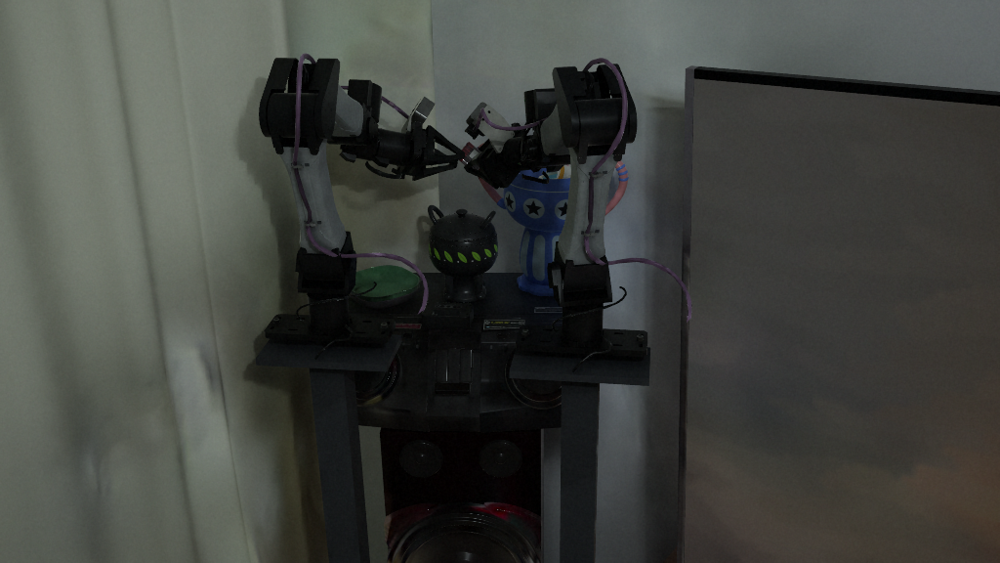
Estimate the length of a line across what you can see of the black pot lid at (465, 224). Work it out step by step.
Physical size ≈ 11.4 cm
Edges: (432, 222), (494, 227)
Size in pixels = √((494 - 432)² + (227 - 222)²) = 62 px
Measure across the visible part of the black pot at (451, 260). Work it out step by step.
Physical size ≈ 10.4 cm
Edges: (436, 267), (492, 265)
Size in pixels = √((492 - 436)² + (267 - 265)²) = 56 px
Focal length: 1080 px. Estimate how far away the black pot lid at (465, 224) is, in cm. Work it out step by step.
Distance from the camera = focal length × physical size / size in pixels = 1080 × 11.4 / 62 = 198.6 cm
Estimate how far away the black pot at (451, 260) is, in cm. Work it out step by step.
Distance from the camera = focal length × physical size / size in pixels = 1080 × 10.4 / 56 = 200.6 cm
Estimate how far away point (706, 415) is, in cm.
181.3
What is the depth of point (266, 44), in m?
1.692
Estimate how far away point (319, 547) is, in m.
2.088
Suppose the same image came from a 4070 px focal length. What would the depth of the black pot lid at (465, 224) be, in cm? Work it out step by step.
Distance from the camera = focal length × physical size / size in pixels = 4070 × 11.4 / 62 = 748.4 cm
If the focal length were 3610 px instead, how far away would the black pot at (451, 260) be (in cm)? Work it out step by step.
Distance from the camera = focal length × physical size / size in pixels = 3610 × 10.4 / 56 = 670.4 cm
